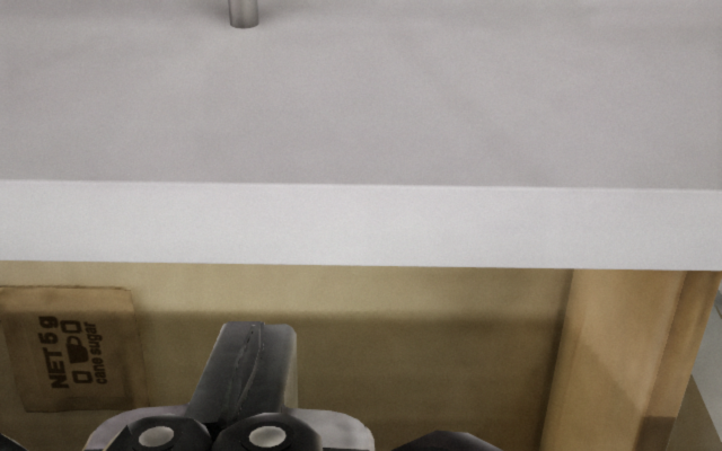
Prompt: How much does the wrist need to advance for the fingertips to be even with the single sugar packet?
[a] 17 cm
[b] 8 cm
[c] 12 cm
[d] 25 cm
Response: a

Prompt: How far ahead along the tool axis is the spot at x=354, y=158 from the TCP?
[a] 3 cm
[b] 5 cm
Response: a

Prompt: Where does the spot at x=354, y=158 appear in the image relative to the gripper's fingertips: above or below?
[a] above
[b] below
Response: a

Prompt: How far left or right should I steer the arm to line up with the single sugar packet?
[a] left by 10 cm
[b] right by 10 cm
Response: a

